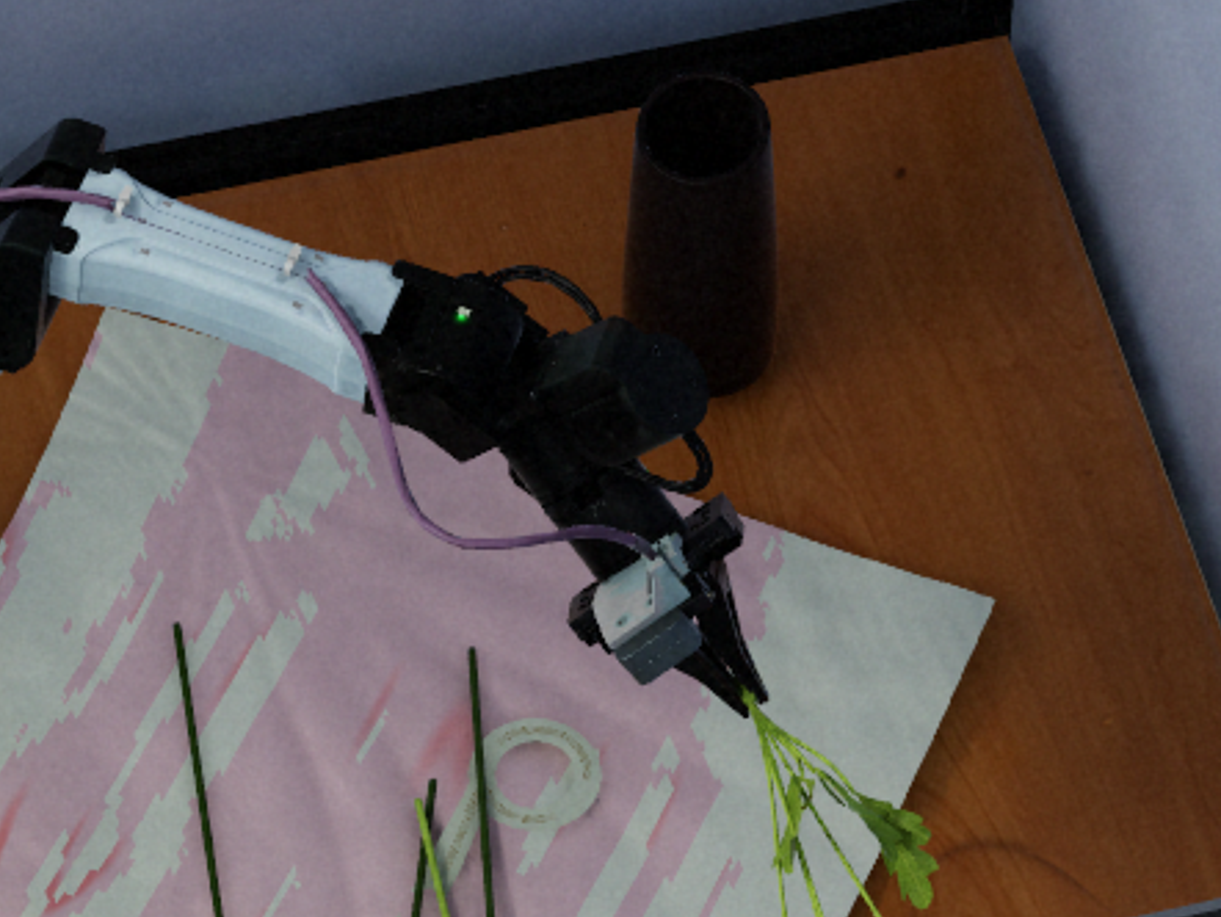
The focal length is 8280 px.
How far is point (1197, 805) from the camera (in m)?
4.73
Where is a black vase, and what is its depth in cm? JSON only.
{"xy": [705, 252], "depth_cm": 475.6}
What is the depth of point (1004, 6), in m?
5.11
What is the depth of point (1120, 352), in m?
4.92
